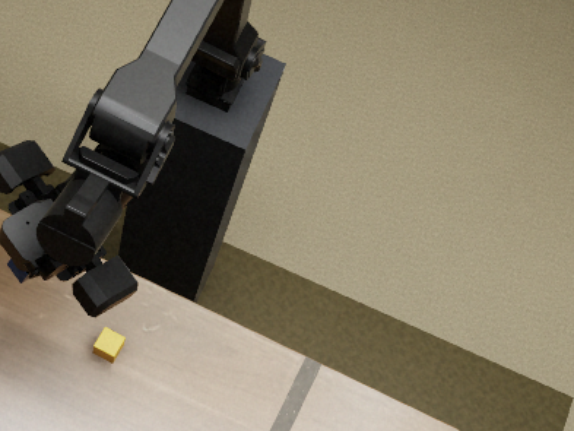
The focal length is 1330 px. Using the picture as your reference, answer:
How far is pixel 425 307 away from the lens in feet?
8.028

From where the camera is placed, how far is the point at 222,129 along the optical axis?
1.686m

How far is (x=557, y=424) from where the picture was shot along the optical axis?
2402mm

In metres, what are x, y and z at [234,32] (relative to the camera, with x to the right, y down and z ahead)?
(-0.059, -0.205, 1.496)

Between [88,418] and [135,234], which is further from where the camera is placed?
[135,234]

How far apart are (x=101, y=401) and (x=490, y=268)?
1.155 meters

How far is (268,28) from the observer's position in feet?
8.604

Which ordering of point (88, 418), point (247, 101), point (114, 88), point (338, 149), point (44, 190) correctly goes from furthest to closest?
point (338, 149) > point (247, 101) > point (88, 418) > point (44, 190) > point (114, 88)

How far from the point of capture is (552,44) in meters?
2.730

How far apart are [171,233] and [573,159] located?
98.6cm

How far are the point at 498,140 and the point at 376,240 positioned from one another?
1.126ft

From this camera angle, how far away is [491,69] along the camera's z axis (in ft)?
8.790

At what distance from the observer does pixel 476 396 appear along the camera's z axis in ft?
7.860

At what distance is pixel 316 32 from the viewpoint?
263.9 centimetres

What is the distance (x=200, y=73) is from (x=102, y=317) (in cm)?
32.5

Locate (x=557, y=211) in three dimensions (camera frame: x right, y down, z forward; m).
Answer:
(0.525, -0.009, 2.577)

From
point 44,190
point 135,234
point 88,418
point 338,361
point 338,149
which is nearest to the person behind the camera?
point 44,190

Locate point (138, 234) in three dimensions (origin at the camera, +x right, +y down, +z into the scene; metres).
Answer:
(-0.229, 0.029, 2.045)

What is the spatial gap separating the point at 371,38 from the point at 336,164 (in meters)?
0.294

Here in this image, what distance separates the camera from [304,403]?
1560 millimetres

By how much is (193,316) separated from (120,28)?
1.114 meters

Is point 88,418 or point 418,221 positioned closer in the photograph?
point 88,418

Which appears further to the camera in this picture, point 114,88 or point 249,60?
point 249,60
